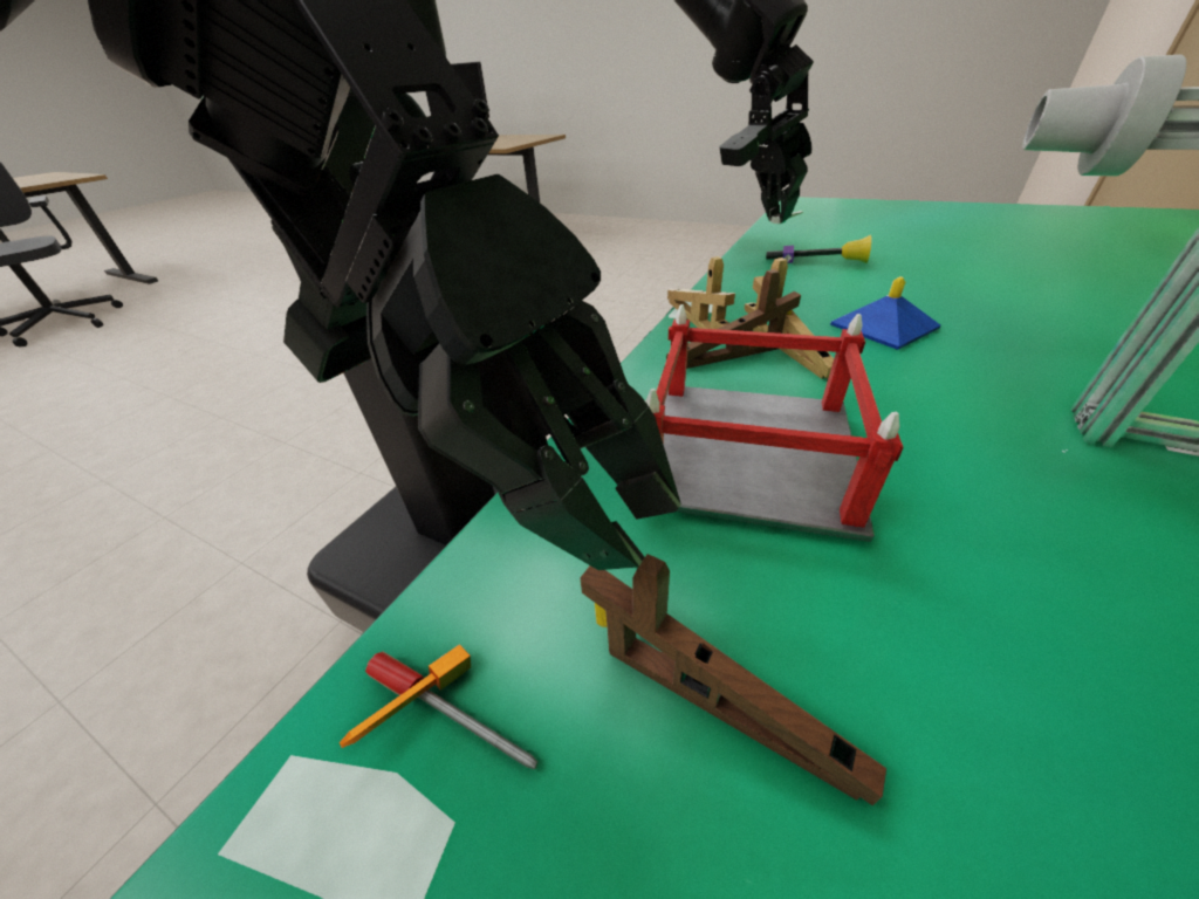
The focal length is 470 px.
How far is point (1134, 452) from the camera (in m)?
0.416
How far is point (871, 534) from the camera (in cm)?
34.8
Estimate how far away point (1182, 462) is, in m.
0.403
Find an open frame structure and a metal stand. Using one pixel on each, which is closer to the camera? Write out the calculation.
Open frame structure: pixel (717, 458), depth ≈ 42.4 cm
Metal stand: pixel (1150, 359), depth ≈ 37.5 cm
Comparison: 37.5 < 42.4
Answer: metal stand
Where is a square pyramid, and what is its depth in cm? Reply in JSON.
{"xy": [877, 316], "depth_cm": 60.4}
